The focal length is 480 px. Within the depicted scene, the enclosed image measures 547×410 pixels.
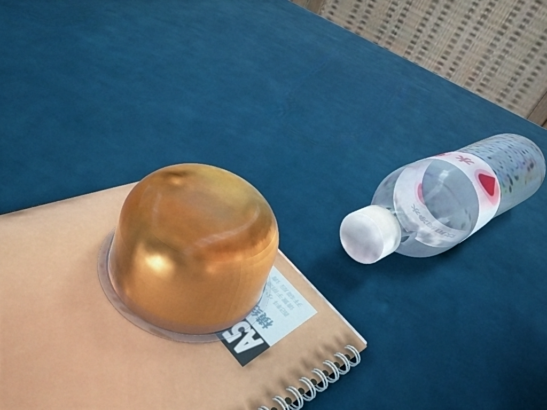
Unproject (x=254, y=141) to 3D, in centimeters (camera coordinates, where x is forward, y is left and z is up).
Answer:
(37.2, 1.5, 4.9)

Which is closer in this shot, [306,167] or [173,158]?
[173,158]

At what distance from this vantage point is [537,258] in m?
0.382

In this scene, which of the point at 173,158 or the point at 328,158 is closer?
the point at 173,158

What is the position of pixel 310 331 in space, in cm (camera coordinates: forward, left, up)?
(23.9, -1.8, -6.3)

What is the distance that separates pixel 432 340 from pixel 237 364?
12.3cm

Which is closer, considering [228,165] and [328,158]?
[228,165]

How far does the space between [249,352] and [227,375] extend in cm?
1.6

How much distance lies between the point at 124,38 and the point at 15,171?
21.0cm

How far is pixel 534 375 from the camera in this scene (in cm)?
28.1

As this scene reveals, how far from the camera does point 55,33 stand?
39.3 cm

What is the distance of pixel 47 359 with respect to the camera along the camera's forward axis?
186 mm

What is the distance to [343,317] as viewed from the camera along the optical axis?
0.255 meters

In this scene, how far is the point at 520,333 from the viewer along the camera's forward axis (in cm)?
30.5

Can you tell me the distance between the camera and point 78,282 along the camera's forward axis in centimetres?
21.6

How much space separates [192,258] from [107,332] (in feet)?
0.164

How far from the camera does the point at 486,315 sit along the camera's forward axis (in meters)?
0.307
